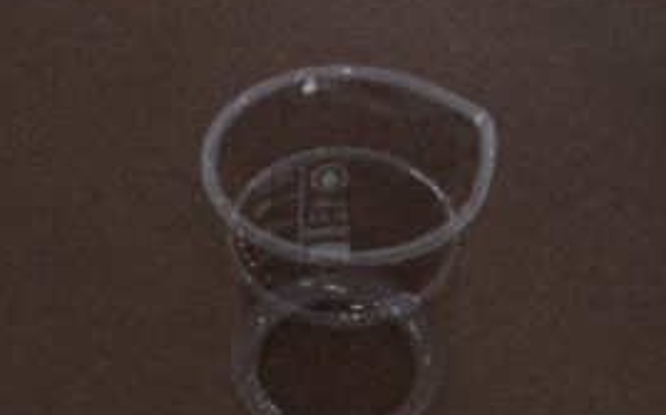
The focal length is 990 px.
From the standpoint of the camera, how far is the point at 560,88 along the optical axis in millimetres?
279

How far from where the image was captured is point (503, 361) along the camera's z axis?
21.3cm

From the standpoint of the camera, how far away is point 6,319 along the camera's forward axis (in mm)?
219

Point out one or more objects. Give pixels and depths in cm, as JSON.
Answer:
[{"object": "clear cup", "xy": [376, 287], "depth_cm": 16.0}]

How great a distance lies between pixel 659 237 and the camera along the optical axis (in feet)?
0.783

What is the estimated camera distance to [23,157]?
0.254 metres
